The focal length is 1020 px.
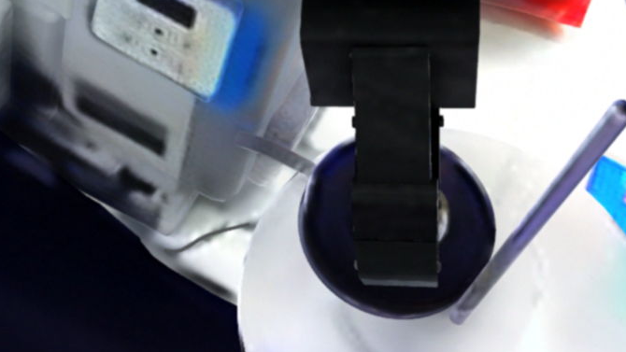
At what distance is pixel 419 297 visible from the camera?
0.425 meters

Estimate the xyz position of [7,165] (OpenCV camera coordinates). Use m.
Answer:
(-0.159, -0.005, 0.529)

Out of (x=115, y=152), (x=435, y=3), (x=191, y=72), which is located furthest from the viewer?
(x=115, y=152)

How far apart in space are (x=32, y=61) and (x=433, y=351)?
0.252m

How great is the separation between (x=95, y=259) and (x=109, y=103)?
0.082 m

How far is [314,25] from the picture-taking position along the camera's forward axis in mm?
302

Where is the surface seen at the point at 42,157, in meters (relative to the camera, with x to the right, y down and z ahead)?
(-0.145, -0.010, 0.545)

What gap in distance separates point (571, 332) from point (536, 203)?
0.365 ft

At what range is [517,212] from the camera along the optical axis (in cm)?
47.6

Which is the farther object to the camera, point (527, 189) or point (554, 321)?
point (527, 189)

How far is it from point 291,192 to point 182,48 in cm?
8.3

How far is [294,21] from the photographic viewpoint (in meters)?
0.447

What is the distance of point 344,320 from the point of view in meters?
0.433

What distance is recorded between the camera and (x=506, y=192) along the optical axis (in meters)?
0.480

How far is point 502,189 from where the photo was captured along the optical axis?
48.0 cm

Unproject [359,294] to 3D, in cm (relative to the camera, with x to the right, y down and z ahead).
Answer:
(1.9, 4.9, 42.4)

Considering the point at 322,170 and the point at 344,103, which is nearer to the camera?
the point at 344,103

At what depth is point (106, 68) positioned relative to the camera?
51.2cm

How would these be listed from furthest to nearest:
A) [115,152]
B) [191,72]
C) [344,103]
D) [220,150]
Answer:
[115,152], [220,150], [191,72], [344,103]

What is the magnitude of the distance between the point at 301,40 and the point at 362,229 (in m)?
0.066

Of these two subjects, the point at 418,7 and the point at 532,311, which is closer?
the point at 418,7

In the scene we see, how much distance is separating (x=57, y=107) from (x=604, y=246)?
0.975ft

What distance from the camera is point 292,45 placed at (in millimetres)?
469
